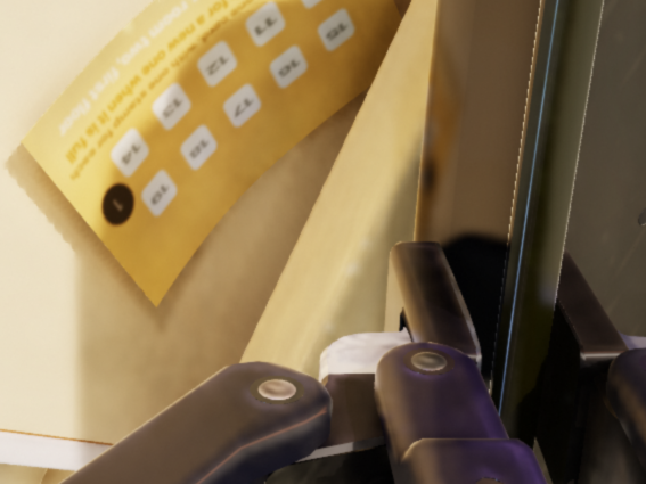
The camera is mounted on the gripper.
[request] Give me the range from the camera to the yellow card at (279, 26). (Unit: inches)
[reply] Along the camera's viewing axis, the yellow card at (279, 26) is 9.3 in out.
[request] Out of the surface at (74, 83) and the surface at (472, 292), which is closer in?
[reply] Weighing the surface at (74, 83) against the surface at (472, 292) for camera distance, the nearer is the surface at (472, 292).
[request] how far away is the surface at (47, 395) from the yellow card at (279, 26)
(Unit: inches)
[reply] Between the yellow card at (279, 26) and the surface at (47, 395), the distance is 3.7 in.
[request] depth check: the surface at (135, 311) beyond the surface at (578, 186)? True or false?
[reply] True
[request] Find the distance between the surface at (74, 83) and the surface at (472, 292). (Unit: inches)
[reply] Measured in 3D, the distance from the surface at (74, 83) to the surface at (472, 292) is 3.6 in.
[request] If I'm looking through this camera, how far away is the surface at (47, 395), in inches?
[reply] The range from the camera to the surface at (47, 395) is 9.4 in.
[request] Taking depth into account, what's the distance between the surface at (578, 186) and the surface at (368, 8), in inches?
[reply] The straight-line distance between the surface at (578, 186) and the surface at (368, 8) is 3.0 in.
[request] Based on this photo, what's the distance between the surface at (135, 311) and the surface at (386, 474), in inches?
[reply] The surface at (386, 474) lies at a distance from the surface at (135, 311) of about 5.3 in.
